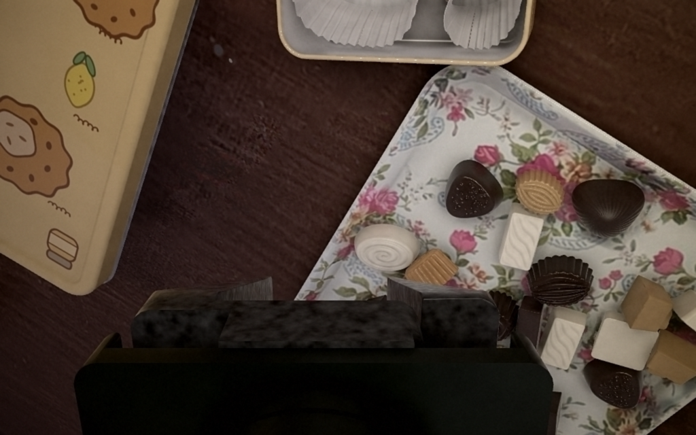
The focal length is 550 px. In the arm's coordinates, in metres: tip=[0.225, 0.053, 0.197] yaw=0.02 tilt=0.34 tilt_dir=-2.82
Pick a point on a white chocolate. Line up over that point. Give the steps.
White chocolate: pixel (391, 243)
Going straight down, the gripper lands at: (402, 188)
Error right in the picture ≈ -0.002 m
Error up in the picture ≈ -0.029 m
Picture right, in the arm's axes = (cos(yaw), sin(yaw)) = (cos(0.02), sin(0.02)) = (1.000, 0.020)
Picture up, in the arm's axes = (-sin(yaw), cos(yaw)) = (-0.020, 1.000)
Move = error right × picture right + error up × picture up = -0.002 × (1.000, 0.020) + (-0.029) × (-0.020, 1.000) = (-0.001, -0.029) m
Target = tip + move = (0.225, 0.053) + (-0.001, -0.029) = (0.224, 0.024) m
Distance to move = √((-0.001)² + (-0.029)²) = 0.029 m
Already lined up (within 0.02 m)? 0.029 ≥ 0.02, so no
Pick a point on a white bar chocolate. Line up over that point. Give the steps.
White bar chocolate: pixel (525, 242)
Going straight down, the gripper lands at: (402, 188)
Error right in the picture ≈ 0.073 m
Error up in the picture ≈ -0.018 m
Picture right, in the arm's axes = (cos(yaw), sin(yaw)) = (cos(0.02), sin(0.02)) = (1.000, 0.020)
Picture up, in the arm's axes = (-sin(yaw), cos(yaw)) = (-0.020, 1.000)
Move = error right × picture right + error up × picture up = 0.073 × (1.000, 0.020) + (-0.018) × (-0.020, 1.000) = (0.073, -0.017) m
Target = tip + move = (0.225, 0.053) + (0.073, -0.017) = (0.298, 0.036) m
Distance to move = √(0.073² + (-0.017)²) = 0.075 m
Already lined up (within 0.02 m)? 0.075 ≥ 0.02, so no
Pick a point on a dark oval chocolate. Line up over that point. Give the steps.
Dark oval chocolate: pixel (576, 283)
Going straight down, the gripper lands at: (402, 188)
Error right in the picture ≈ 0.100 m
Error up in the picture ≈ -0.036 m
Picture right, in the arm's axes = (cos(yaw), sin(yaw)) = (cos(0.02), sin(0.02)) = (1.000, 0.020)
Picture up, in the arm's axes = (-sin(yaw), cos(yaw)) = (-0.020, 1.000)
Move = error right × picture right + error up × picture up = 0.100 × (1.000, 0.020) + (-0.036) × (-0.020, 1.000) = (0.101, -0.034) m
Target = tip + move = (0.225, 0.053) + (0.101, -0.034) = (0.326, 0.019) m
Distance to move = √(0.101² + (-0.034)²) = 0.107 m
Already lined up (within 0.02 m)? 0.107 ≥ 0.02, so no
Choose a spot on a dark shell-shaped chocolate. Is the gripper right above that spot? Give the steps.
Dark shell-shaped chocolate: pixel (601, 217)
Going straight down, the gripper lands at: (402, 188)
Error right in the picture ≈ 0.106 m
Error up in the picture ≈ 0.005 m (measured parallel to the ground, though from here the point appears below the landing spot)
Picture right, in the arm's axes = (cos(yaw), sin(yaw)) = (cos(0.02), sin(0.02)) = (1.000, 0.020)
Picture up, in the arm's axes = (-sin(yaw), cos(yaw)) = (-0.020, 1.000)
Move = error right × picture right + error up × picture up = 0.106 × (1.000, 0.020) + 0.005 × (-0.020, 1.000) = (0.106, 0.007) m
Target = tip + move = (0.225, 0.053) + (0.106, 0.007) = (0.331, 0.060) m
Distance to move = √(0.106² + 0.007²) = 0.106 m
Lined up (within 0.02 m)? 0.106 ≥ 0.02, so no
